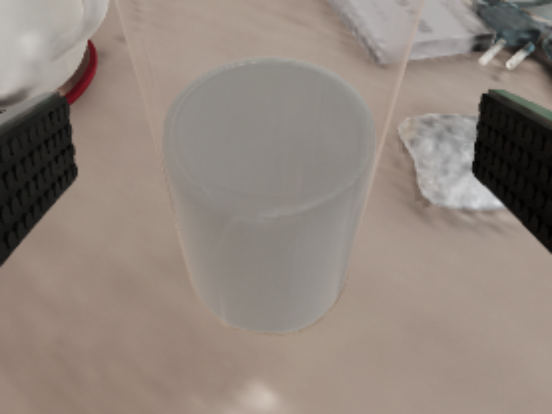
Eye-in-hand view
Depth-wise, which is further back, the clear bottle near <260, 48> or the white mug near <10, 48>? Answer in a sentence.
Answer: The white mug lies farther out.
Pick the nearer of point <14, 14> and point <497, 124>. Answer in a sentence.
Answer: Pretty sure it's point <497, 124>.
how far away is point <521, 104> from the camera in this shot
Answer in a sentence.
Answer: It's 97 mm away.
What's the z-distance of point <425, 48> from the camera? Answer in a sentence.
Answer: Point <425, 48> sits about 274 mm away.
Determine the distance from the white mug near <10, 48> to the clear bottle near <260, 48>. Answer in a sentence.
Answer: It's about 182 mm.
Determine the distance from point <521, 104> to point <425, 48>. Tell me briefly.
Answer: Roughly 193 mm in a straight line.
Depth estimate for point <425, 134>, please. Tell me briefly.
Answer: Estimated at 236 mm.
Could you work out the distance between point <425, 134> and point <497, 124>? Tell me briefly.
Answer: approx 135 mm
